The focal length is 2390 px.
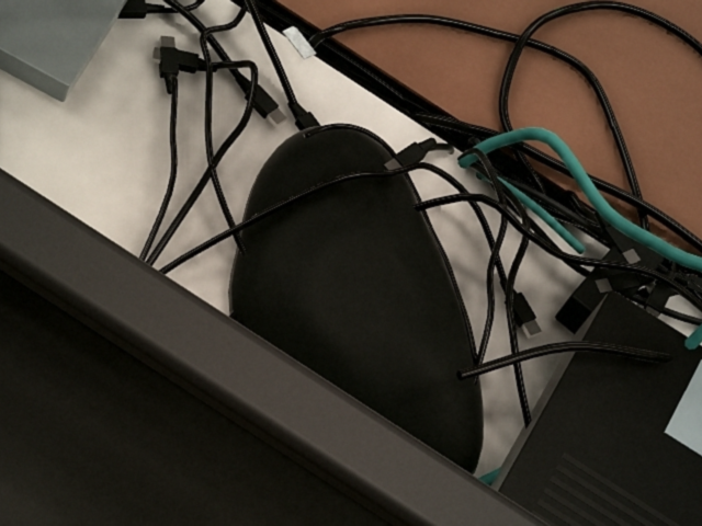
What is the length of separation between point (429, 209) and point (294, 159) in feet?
0.338

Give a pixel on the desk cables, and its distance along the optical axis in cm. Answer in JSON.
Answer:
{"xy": [414, 19], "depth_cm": 157.9}

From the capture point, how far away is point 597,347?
141.1 centimetres

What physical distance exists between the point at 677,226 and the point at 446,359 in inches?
8.50

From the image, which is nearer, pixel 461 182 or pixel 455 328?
pixel 455 328

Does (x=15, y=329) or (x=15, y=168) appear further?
(x=15, y=168)

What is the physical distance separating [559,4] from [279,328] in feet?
1.172

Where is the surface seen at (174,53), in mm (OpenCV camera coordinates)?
(-111, -133, 1513)

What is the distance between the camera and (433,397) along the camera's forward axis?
1.409 meters

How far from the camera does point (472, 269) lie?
150.9 cm

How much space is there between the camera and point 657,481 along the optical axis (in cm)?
140.0

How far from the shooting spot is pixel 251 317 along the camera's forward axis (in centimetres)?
142.2

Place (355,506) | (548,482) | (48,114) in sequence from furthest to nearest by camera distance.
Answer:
(48,114) > (548,482) > (355,506)

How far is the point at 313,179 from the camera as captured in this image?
1.458 metres

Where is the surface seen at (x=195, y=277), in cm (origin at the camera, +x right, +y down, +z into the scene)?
(-9.4, 0.9, 144.6)

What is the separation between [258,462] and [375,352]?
0.535 meters

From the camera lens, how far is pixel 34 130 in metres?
1.463

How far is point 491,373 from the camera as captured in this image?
1475 millimetres
